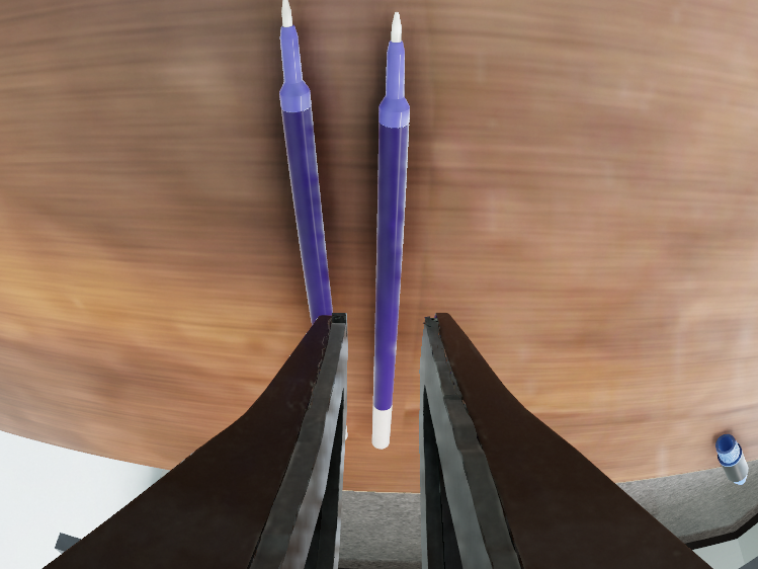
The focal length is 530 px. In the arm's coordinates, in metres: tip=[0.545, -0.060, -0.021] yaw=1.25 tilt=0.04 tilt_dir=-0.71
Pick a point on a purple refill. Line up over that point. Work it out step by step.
Purple refill: pixel (396, 142)
Where the gripper would land: (385, 284)
Gap right in the picture ~ 0.001 m
Gap up in the picture ~ 0.033 m
Picture right, in the arm's axes = (cos(yaw), sin(yaw)) = (cos(1.25), sin(1.25)) = (0.315, 0.949)
Picture up, in the arm's axes = (-sin(yaw), cos(yaw)) = (-0.949, 0.315)
Move = gap right * picture right + gap up * picture up = 0.001 * (0.315, 0.949) + 0.033 * (-0.949, 0.315) = (-0.031, 0.011) m
Target = tip + move = (0.545, -0.060) + (-0.031, 0.011) = (0.514, -0.049) m
Length of the move = sqrt((-0.031)**2 + 0.011**2) = 0.033 m
Lined up already (within 0.02 m)? 0.033 >= 0.02, so no
